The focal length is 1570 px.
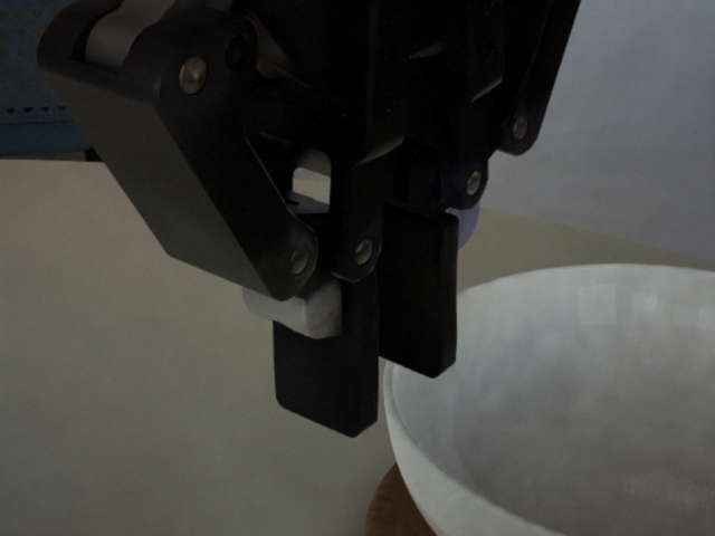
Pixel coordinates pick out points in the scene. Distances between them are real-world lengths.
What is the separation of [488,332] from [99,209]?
0.27 m

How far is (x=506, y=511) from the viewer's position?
1.325ft

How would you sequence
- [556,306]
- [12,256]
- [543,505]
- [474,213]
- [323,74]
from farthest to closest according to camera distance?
[12,256], [556,306], [543,505], [474,213], [323,74]

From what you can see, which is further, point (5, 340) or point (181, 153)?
point (5, 340)

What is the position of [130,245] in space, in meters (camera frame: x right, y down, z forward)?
(-0.102, -0.010, 0.705)

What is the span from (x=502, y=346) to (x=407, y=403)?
0.06 m

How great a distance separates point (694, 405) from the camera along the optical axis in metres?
0.54

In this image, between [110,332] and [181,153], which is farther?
[110,332]

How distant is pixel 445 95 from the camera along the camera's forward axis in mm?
296

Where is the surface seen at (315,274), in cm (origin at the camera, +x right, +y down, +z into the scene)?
(-0.8, 0.1, 28.7)

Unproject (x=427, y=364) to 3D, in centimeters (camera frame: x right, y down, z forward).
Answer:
(1.5, 2.0, 32.9)

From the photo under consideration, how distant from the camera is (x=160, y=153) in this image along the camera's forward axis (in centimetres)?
24.6

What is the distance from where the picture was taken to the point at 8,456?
54.3cm

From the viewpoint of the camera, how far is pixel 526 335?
1.762 feet

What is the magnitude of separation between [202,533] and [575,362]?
14.1 centimetres

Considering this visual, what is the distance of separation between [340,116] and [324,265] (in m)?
0.03

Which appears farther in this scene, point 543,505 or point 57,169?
point 57,169

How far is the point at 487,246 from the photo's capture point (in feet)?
2.35

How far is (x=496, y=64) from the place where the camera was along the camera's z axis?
296mm

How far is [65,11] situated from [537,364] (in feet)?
1.05

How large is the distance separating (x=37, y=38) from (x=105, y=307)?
640 mm

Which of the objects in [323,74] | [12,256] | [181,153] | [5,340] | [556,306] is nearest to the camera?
[181,153]

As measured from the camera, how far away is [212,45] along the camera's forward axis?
238 millimetres
